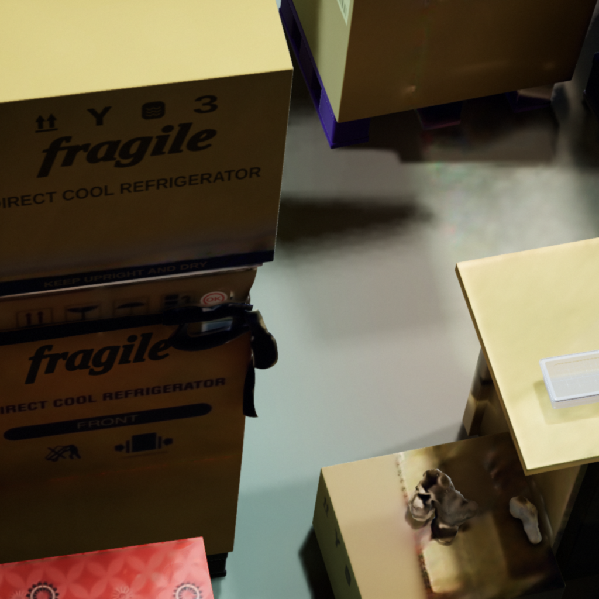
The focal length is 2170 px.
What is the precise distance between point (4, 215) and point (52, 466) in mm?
1018

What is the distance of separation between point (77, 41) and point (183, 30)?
0.193 m

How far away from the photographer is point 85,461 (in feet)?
16.231

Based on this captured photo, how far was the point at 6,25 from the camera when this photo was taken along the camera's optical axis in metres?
3.894

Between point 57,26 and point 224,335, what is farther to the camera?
point 224,335

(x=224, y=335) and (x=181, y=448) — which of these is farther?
(x=181, y=448)

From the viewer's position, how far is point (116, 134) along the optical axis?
393.7 cm

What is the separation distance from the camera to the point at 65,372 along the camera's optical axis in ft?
15.084

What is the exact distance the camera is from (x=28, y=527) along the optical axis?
516.4cm

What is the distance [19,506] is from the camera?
16.621 feet

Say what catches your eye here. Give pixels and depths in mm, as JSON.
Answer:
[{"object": "crumpled rag", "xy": [450, 515], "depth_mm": 5336}, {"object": "clear tub", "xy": [579, 372], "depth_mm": 5043}, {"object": "black strap", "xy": [264, 344], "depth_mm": 4604}]

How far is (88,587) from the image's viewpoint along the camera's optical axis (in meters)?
4.720

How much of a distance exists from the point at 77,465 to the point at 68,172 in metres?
1.139

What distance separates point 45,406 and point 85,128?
3.212 feet

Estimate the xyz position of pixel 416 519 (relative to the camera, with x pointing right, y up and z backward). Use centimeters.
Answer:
(29.0, -54.4, -536.9)

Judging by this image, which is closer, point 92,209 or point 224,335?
point 92,209

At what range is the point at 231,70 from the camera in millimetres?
3872

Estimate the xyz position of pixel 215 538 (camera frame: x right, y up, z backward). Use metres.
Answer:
(-0.208, -0.593, -5.397)
